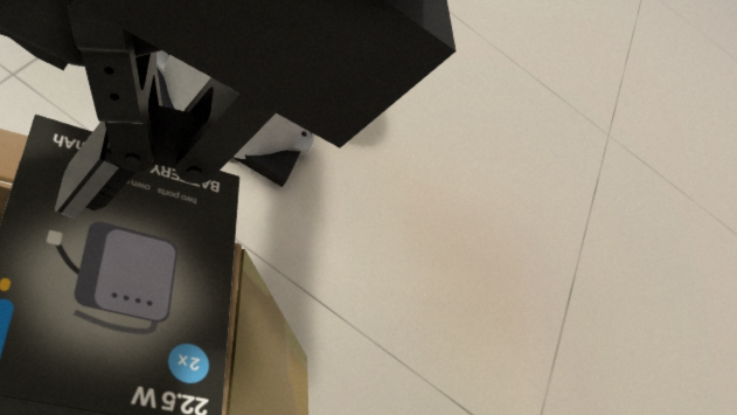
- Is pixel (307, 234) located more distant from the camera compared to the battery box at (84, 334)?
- yes
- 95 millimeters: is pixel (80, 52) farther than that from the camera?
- yes
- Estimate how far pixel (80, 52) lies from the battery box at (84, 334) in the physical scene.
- 123 millimeters or so.
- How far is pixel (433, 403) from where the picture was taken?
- Pixel (433, 403) sits about 655 millimeters away.
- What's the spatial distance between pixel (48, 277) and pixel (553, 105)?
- That's roughly 928 millimeters.
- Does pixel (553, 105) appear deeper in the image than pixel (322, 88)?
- yes
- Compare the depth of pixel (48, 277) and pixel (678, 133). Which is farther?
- That would be pixel (678, 133).
